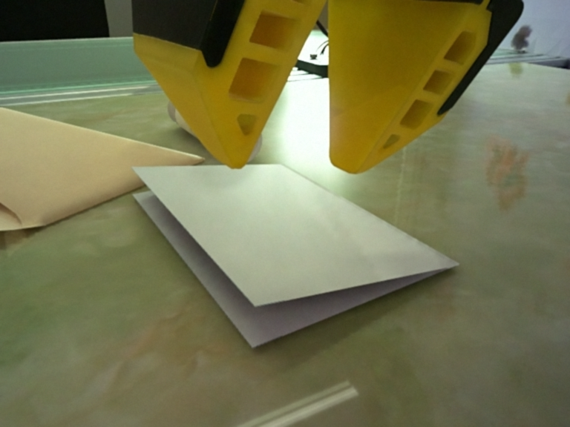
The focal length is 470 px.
1. The spot at column 191, row 84 and the spot at column 382, row 236: which one is nearer to the camera?
the spot at column 191, row 84
2. 10 centimetres — is the folded paper located at column 294, row 230 closer than that to the camera? True or false?
false
3. What's the range from the camera to the spot at column 285, row 243?
16.4 centimetres
4. Report the depth value at the spot at column 163, row 216.
20.2 centimetres
5. How far is the folded paper located at column 294, row 230 away from the spot at column 382, row 236?
3.6 centimetres
6. Looking at this photo, what's the depth of the spot at column 531, row 190?
23.7 centimetres
